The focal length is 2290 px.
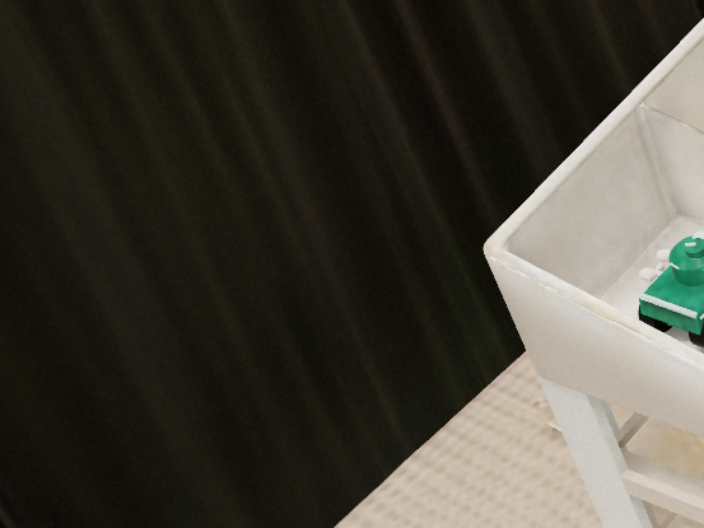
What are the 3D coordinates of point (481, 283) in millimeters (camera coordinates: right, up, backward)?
(69, -10, -1216)

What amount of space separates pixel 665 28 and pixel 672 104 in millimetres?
325

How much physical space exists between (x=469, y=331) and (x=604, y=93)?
0.479 feet

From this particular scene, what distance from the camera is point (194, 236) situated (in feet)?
3.661

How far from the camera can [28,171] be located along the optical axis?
106.9 cm

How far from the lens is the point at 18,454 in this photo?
3.839 feet

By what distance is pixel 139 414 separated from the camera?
3.813 feet

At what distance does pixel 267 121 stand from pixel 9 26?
0.472 feet

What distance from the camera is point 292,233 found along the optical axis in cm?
114.1

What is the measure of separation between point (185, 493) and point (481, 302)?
0.611ft

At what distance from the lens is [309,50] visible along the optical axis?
1.103 metres

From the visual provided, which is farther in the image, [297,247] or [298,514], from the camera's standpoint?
[298,514]

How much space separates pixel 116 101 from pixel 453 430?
23.8 cm

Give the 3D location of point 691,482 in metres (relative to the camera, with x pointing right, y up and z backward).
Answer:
(0.131, -0.085, -0.881)

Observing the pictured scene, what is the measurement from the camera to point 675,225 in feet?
2.954

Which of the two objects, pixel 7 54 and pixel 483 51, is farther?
pixel 483 51

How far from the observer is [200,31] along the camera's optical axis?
1071 mm

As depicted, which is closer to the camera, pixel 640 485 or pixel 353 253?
pixel 640 485

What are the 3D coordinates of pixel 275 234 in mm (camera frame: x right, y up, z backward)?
(-38, 14, -1139)

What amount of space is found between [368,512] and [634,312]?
28.9 centimetres

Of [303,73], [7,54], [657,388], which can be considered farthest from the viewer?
[303,73]

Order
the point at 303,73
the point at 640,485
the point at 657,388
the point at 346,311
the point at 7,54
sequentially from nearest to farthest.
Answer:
1. the point at 657,388
2. the point at 640,485
3. the point at 7,54
4. the point at 303,73
5. the point at 346,311

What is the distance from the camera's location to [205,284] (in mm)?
1132
